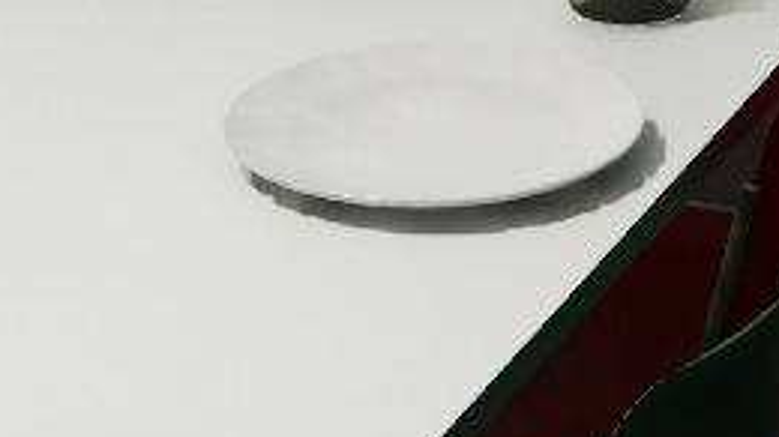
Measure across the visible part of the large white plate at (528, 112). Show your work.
Actual size ≈ 26.2 cm
Edges: (224, 124), (643, 124)
Size in pixels = 643 - 224 = 419 px
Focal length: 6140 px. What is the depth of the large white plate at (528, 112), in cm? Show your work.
Depth = focal length × actual size / size in pixels = 6140 × 26.2 / 419 = 383.9 cm
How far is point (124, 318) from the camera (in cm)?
363.2
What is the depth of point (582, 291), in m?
3.678
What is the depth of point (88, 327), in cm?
362.1
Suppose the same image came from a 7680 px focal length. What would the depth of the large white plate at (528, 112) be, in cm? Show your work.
Depth = focal length × actual size / size in pixels = 7680 × 26.2 / 419 = 480.2 cm
